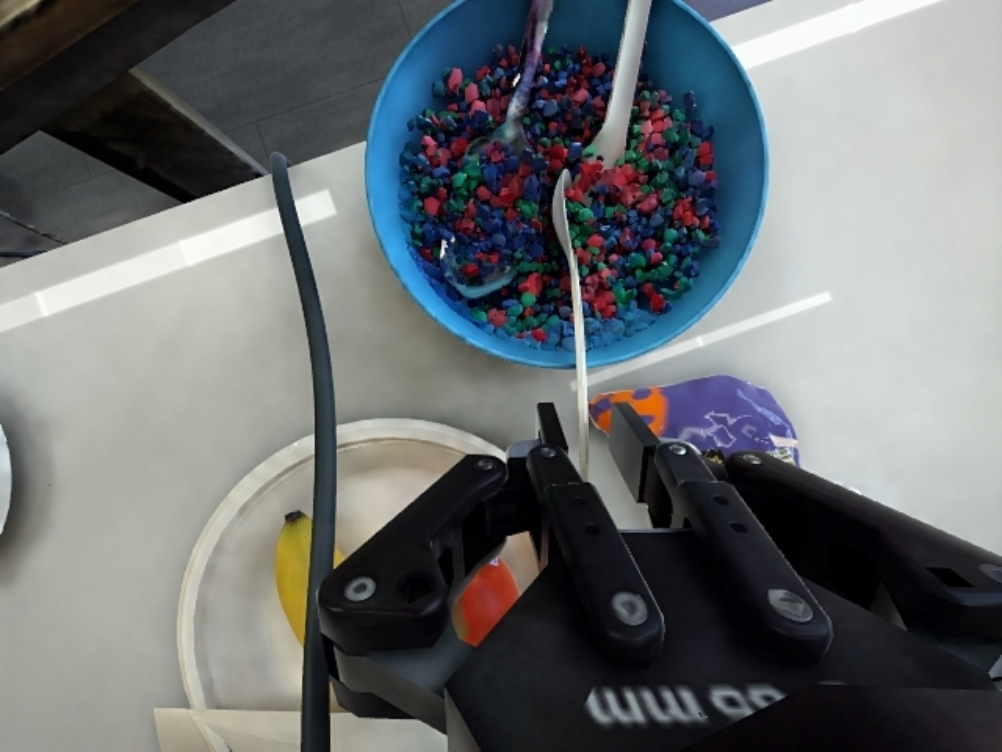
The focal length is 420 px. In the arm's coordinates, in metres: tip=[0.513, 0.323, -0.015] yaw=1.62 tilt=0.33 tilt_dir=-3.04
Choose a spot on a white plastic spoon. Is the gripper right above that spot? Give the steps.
White plastic spoon: at (561, 218)
Where the gripper would land: (554, 410)
Offset right in the picture ≈ -0.005 m
Offset up in the picture ≈ 0.089 m
Picture right, in the arm's axes = (cos(yaw), sin(yaw)) = (cos(1.62), sin(1.62)) = (-0.049, 0.999)
Picture up, in the arm's axes = (-sin(yaw), cos(yaw)) = (-0.999, -0.049)
Move = offset right × picture right + offset up × picture up = -0.005 × (-0.049, 0.999) + 0.089 × (-0.999, -0.049) = (-0.089, -0.009) m
New position = tip + move = (0.513, 0.323) + (-0.089, -0.009) = (0.424, 0.314) m
Distance to move = √((-0.089)² + (-0.009)²) = 0.089 m
Lined up (within 0.02 m)? 0.089 ≥ 0.02, so no
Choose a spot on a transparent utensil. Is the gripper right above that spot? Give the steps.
Transparent utensil: at (525, 71)
Where the gripper would land: (554, 410)
Offset right in the picture ≈ -0.019 m
Offset up in the picture ≈ 0.155 m
Picture right, in the arm's axes = (cos(yaw), sin(yaw)) = (cos(1.62), sin(1.62)) = (-0.049, 0.999)
Picture up, in the arm's axes = (-sin(yaw), cos(yaw)) = (-0.999, -0.049)
Move = offset right × picture right + offset up × picture up = -0.019 × (-0.049, 0.999) + 0.155 × (-0.999, -0.049) = (-0.154, -0.027) m
New position = tip + move = (0.513, 0.323) + (-0.154, -0.027) = (0.359, 0.296) m
Distance to move = √((-0.154)² + (-0.027)²) = 0.156 m
Lined up (within 0.02 m)? 0.156 ≥ 0.02, so no
